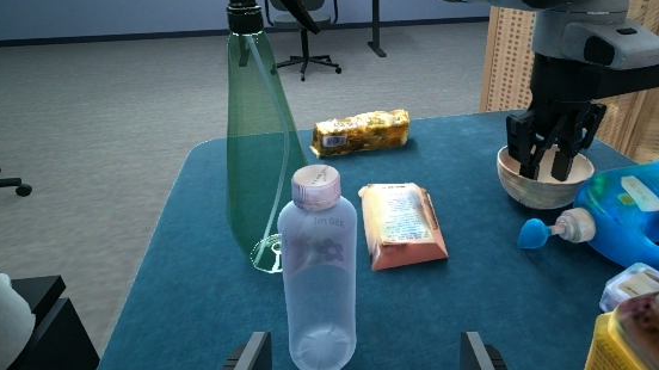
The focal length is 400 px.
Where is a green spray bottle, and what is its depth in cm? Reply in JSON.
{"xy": [265, 139], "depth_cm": 35.8}
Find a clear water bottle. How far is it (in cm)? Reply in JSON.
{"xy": [305, 245], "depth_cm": 25.9}
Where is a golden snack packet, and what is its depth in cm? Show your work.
Location: (376, 137)
Endpoints: (312, 139), (408, 126)
Apparent size = sqrt((408 - 312)^2 + (139 - 126)^2) = 97 px
Real size: about 16.3 cm
Depth = focal length * real size / apparent size = 400 * 16.3 / 97 = 67.2 cm
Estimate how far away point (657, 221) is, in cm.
42.1
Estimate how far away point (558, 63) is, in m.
0.424
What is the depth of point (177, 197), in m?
0.559
